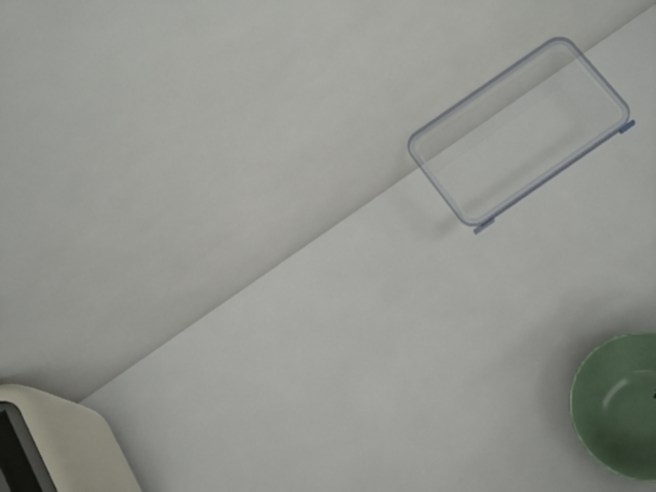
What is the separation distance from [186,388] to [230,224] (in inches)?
7.79

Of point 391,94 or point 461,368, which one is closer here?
point 391,94

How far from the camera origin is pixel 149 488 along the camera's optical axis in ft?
3.210

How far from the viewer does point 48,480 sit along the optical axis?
84.1 cm

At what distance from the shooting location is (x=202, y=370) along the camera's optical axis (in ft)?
3.300

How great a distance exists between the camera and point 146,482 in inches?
38.62

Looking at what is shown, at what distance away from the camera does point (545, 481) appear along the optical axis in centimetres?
90.4

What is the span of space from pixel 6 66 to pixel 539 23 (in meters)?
0.518

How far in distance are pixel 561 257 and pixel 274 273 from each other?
0.933ft

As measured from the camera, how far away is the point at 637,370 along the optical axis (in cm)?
90.4

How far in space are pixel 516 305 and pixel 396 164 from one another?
7.10 inches

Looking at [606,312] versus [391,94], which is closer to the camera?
[391,94]

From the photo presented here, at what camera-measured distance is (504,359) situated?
947 mm

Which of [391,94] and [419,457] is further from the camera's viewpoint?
[419,457]

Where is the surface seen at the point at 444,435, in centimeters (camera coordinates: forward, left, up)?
(93.6, -10.8, -17.5)

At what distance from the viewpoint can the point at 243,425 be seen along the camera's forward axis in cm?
97.9

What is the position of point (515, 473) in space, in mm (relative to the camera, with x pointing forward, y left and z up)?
(912, -169, -205)
